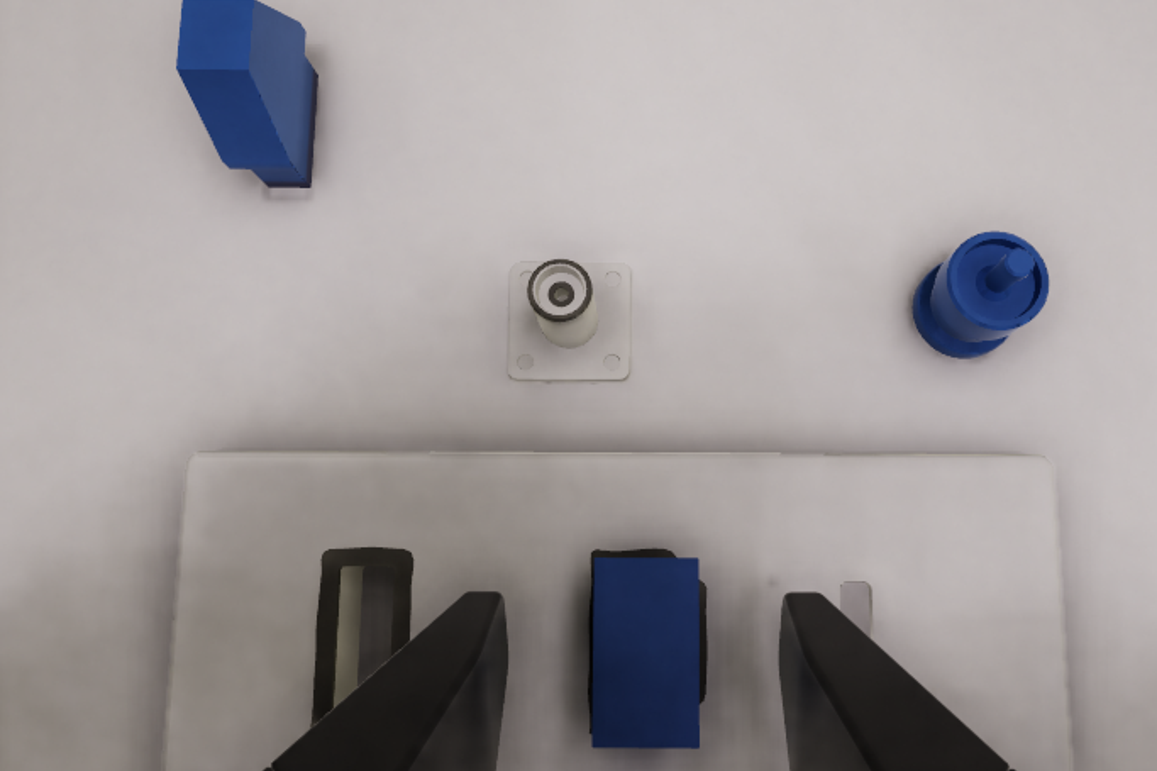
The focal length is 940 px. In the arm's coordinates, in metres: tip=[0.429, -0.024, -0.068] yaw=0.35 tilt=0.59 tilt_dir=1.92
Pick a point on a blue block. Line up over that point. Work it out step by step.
Blue block: pixel (246, 61)
Where the gripper would land: (644, 619)
Offset right in the image ≈ -0.048 m
Offset up in the image ≈ 0.069 m
Image right, in the arm's axes = (cos(yaw), sin(yaw)) = (cos(0.35), sin(0.35)) = (0.939, 0.343)
Image up, in the arm's axes = (-sin(yaw), cos(yaw)) = (-0.343, 0.939)
Move = offset right * image right + offset up * image up = -0.048 * (0.939, 0.343) + 0.069 * (-0.343, 0.939) = (-0.069, 0.048) m
Target = tip + move = (0.429, -0.024) + (-0.069, 0.048) = (0.360, 0.024) m
Length of the move = sqrt((-0.069)^2 + 0.048^2) = 0.084 m
Lined up to begin with (within 0.02 m)? 0.084 >= 0.02, so no
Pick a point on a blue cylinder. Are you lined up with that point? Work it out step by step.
Blue cylinder: pixel (959, 293)
Where the gripper would land: (644, 619)
Offset right in the image ≈ 0.041 m
Offset up in the image ≈ 0.042 m
Image right, in the arm's axes = (cos(yaw), sin(yaw)) = (cos(0.35), sin(0.35)) = (0.939, 0.343)
Image up, in the arm's axes = (-sin(yaw), cos(yaw)) = (-0.343, 0.939)
Move = offset right * image right + offset up * image up = 0.041 * (0.939, 0.343) + 0.042 * (-0.343, 0.939) = (0.024, 0.054) m
Target = tip + move = (0.429, -0.024) + (0.024, 0.054) = (0.453, 0.030) m
Length of the move = sqrt(0.024^2 + 0.054^2) = 0.059 m
Lined up (within 0.02 m)? 0.059 >= 0.02, so no
